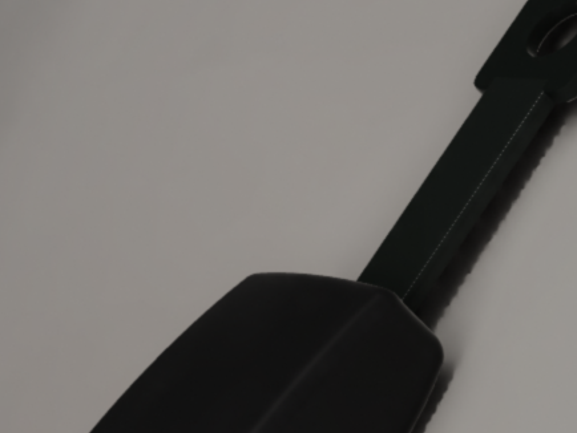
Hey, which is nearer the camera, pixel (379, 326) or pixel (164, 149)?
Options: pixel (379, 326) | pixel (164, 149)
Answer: pixel (379, 326)
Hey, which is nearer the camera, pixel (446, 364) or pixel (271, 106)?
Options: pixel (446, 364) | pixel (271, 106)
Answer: pixel (446, 364)
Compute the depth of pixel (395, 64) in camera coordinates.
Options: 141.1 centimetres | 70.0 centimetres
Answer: 70.0 centimetres
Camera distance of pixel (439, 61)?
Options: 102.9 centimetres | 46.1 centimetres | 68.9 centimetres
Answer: 68.9 centimetres
